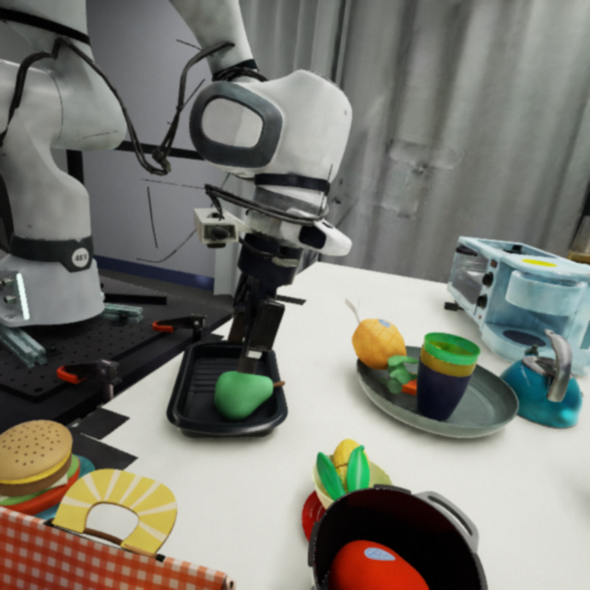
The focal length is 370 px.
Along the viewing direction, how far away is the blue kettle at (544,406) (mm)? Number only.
572
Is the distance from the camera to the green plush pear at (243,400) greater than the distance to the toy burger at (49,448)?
Yes
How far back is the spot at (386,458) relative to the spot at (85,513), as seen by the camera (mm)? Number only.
229
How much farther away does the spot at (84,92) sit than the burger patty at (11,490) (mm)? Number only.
239
